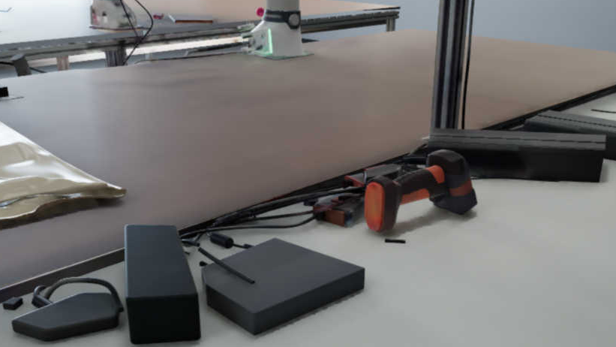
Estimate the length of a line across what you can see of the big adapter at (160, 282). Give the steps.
Actual size ≈ 7.0 cm
Edges: (124, 285), (193, 280)
Size in the image = sqrt((193 - 124)^2 + (285 - 280)^2) = 69 px
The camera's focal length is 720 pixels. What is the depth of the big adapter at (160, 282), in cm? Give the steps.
Distance = focal length * actual size / size in the image = 720 * 7.0 / 69 = 73.0 cm
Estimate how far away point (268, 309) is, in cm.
76.2
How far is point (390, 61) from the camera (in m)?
2.349
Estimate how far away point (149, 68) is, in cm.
211.9
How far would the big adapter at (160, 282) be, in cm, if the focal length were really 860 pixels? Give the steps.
Distance = focal length * actual size / size in the image = 860 * 7.0 / 69 = 87.2 cm
